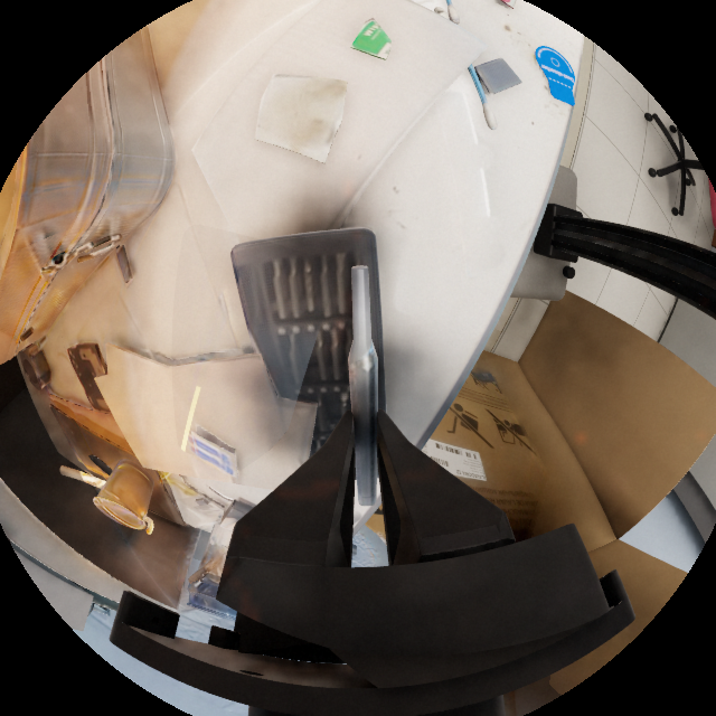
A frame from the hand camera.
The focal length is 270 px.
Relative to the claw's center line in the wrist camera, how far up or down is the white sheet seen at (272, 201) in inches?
Just 3.6 inches up.
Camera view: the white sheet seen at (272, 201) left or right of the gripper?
Easy: left.
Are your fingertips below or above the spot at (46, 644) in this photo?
In the photo, the fingertips are above the spot at (46, 644).
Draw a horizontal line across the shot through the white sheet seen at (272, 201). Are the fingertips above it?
Nope.
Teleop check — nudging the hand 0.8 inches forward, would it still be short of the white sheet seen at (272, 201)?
yep
